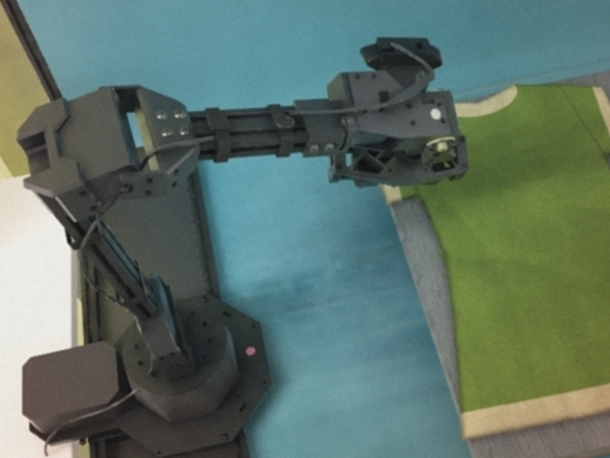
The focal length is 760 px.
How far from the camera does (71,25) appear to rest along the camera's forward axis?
3.315 ft

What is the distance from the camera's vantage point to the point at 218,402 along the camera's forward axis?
3.002ft

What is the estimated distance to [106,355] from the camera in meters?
0.92

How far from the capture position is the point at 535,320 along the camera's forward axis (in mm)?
860

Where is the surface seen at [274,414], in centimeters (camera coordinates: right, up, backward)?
(-3.7, -22.7, -93.9)

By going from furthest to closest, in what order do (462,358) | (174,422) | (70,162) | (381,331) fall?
(381,331)
(174,422)
(462,358)
(70,162)

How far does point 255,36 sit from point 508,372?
578 mm

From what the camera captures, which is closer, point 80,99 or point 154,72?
point 80,99

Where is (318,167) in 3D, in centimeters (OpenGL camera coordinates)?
(2.0, 9.2, -115.5)

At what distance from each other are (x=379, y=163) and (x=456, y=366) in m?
0.24

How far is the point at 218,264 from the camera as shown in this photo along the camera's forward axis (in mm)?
1070

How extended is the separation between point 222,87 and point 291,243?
264 millimetres

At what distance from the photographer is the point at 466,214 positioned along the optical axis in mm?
949

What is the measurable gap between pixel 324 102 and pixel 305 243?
0.42 metres

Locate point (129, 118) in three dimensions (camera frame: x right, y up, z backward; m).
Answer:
(-0.266, 0.168, -1.156)

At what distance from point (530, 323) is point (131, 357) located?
457 mm

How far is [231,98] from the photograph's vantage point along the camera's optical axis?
116.3 cm

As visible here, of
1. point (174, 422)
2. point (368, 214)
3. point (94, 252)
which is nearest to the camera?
point (94, 252)

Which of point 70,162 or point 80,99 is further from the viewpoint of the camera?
point 80,99

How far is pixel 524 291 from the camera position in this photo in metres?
0.88

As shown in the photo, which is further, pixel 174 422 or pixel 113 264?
pixel 174 422

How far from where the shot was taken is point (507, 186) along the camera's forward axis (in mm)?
969

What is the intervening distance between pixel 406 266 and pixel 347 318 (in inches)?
4.43
